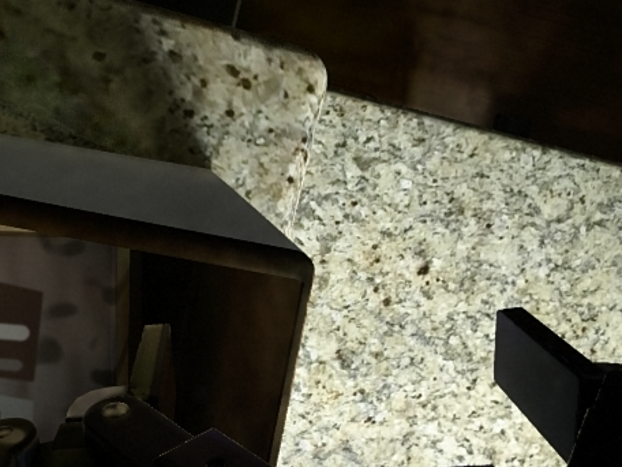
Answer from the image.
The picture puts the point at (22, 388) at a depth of 13.6 cm.
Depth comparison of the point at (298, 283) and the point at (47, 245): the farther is the point at (47, 245).
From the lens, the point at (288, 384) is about 11.0 cm away.
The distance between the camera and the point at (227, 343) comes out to 18.2 cm.
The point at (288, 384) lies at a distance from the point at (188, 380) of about 16.7 cm.
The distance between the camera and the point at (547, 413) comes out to 14.2 cm.
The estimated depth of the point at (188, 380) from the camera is 26.4 cm.
